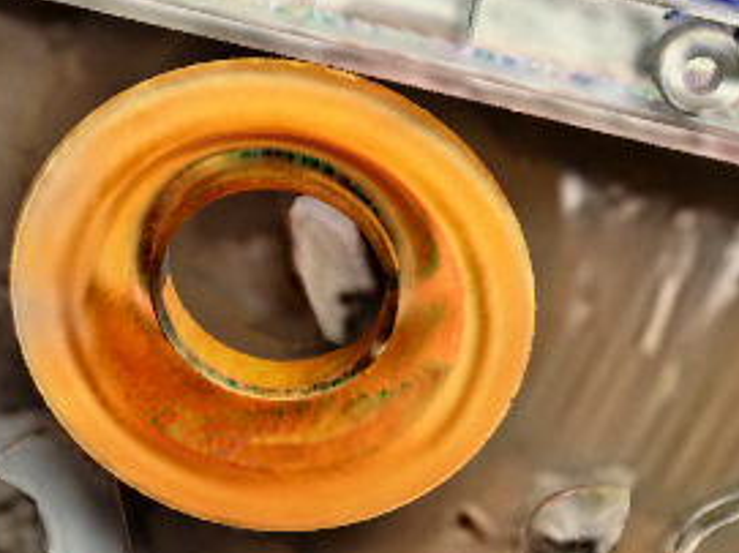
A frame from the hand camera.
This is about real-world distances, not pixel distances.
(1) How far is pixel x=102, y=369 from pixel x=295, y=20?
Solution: 5.2 centimetres
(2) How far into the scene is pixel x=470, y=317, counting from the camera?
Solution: 23.4 centimetres
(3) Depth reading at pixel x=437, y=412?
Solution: 23.8 centimetres
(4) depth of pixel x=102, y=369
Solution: 23.6 centimetres
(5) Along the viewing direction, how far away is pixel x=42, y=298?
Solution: 23.2 centimetres
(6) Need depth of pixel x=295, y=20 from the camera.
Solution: 22.7 centimetres
